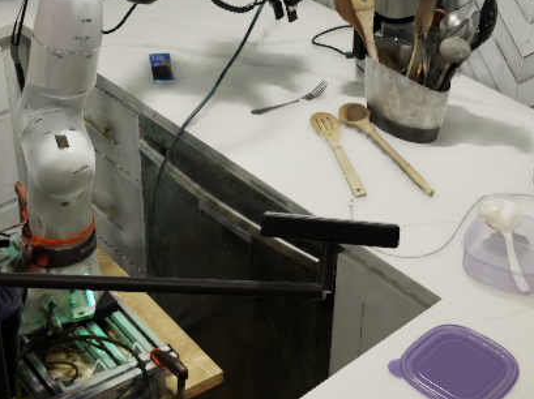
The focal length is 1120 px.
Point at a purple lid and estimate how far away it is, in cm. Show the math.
Position in the image: (464, 367)
Edges: (416, 340), (502, 397)
Span in the image = sqrt((502 - 416)**2 + (397 - 340)**2) = 103 px
Actual span ~ 17.0 cm
Distance from the camera = focal length * actual span / span in the image = 1120 * 17.0 / 103 = 184.9 cm
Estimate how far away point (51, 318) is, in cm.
195.0
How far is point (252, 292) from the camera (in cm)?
139.7
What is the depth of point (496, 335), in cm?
184.2
